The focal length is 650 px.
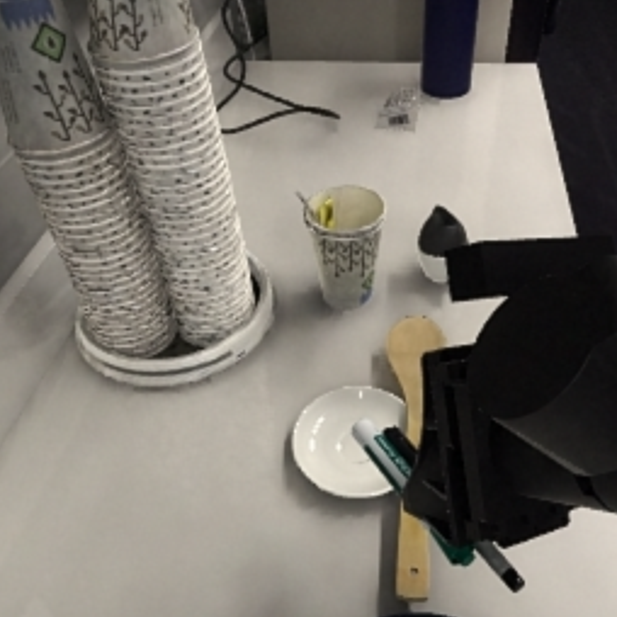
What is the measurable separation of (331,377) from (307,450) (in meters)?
0.10

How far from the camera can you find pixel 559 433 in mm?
215

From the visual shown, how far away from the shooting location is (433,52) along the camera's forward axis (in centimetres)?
108.5

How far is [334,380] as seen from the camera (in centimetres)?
67.9

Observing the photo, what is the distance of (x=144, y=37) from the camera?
0.49 meters

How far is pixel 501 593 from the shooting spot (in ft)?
1.67

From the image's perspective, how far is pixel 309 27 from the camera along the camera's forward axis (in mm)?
1259

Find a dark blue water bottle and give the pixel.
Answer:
[450,40]

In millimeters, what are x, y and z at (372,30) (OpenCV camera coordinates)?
(127, -541, 1241)

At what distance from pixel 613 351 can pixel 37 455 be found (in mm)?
576

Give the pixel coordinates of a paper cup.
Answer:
(355,258)

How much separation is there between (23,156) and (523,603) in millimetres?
540

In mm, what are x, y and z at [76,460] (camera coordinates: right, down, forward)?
(-218, 143, 630)

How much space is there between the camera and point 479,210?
0.88 meters

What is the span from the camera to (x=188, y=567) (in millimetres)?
545
